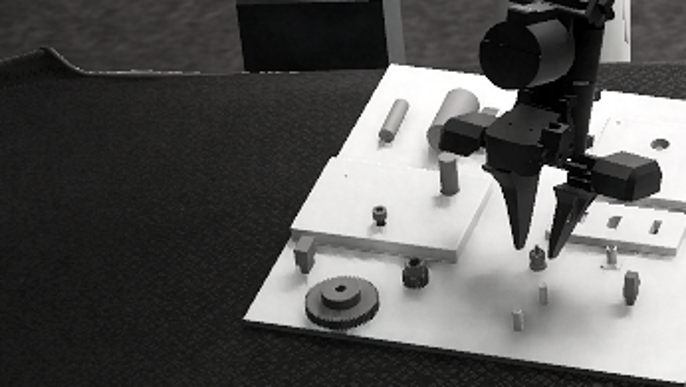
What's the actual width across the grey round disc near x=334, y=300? 0.06 m
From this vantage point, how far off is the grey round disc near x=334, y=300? 2.97 m
